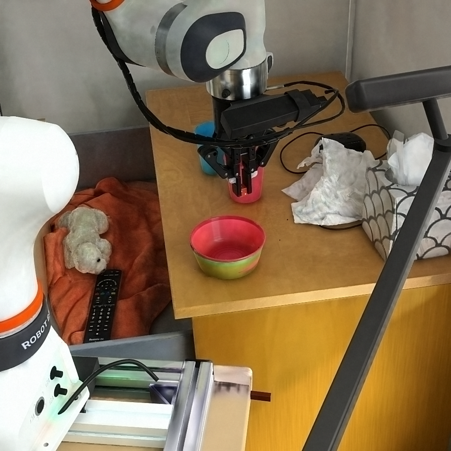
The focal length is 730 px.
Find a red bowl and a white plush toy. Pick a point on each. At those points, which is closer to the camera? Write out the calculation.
Red bowl: at (213, 242), depth ≈ 123.3 cm
White plush toy: at (82, 229), depth ≈ 150.2 cm
Compare the depths: 123.3 < 150.2
Answer: red bowl
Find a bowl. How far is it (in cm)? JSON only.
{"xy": [234, 267], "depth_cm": 114.1}
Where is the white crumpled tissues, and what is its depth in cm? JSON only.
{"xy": [341, 186], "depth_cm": 129.3}
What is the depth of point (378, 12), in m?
1.627
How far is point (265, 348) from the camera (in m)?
1.183
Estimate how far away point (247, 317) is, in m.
1.144
